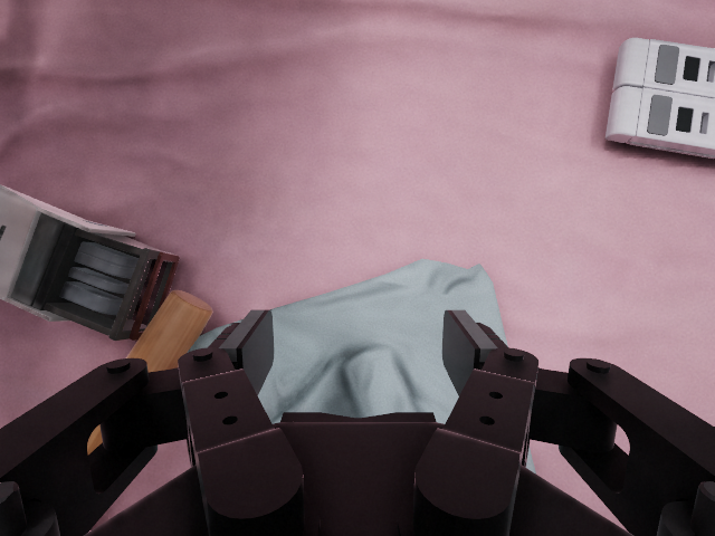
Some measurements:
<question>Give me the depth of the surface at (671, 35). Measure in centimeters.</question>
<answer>24.4 centimetres</answer>
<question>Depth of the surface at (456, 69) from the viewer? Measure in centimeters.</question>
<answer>24.9 centimetres</answer>
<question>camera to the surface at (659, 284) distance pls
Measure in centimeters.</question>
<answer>23.1 centimetres</answer>
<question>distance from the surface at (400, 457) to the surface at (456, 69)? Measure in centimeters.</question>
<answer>25.1 centimetres</answer>
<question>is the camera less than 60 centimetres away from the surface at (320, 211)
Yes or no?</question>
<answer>yes</answer>
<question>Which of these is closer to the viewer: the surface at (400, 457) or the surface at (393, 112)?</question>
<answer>the surface at (400, 457)</answer>
